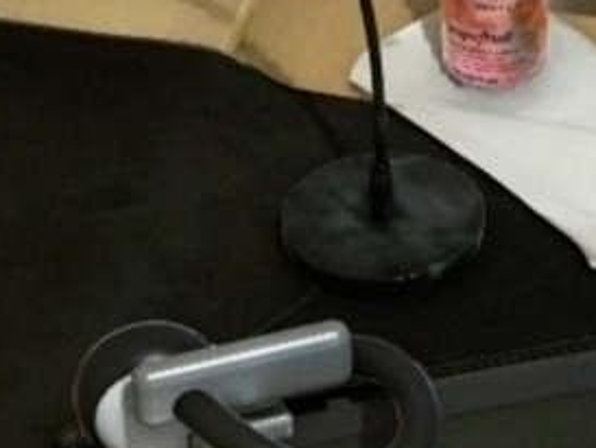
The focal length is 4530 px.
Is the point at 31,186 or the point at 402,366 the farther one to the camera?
the point at 31,186

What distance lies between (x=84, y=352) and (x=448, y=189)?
0.251m

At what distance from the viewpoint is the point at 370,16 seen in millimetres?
2604

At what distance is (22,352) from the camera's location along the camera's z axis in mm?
2617

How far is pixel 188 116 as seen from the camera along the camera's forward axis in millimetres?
2782

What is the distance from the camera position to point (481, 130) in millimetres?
2785

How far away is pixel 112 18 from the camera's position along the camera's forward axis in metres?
2.876

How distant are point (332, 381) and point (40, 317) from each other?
2.989 ft

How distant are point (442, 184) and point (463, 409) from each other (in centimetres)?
92.8

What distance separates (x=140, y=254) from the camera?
2689 mm

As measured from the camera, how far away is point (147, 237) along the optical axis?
2700mm

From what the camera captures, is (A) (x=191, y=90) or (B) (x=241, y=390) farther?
(A) (x=191, y=90)

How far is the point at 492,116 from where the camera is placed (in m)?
2.794

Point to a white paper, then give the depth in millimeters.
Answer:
[581, 173], 2744 millimeters

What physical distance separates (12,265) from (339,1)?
0.343m

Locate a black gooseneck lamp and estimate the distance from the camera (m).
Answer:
(383, 213), 2.687 m

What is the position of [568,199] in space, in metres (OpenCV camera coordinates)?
(0.162, -0.014, 2.726)

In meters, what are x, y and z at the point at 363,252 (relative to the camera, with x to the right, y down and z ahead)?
(0.039, 0.017, 2.671)
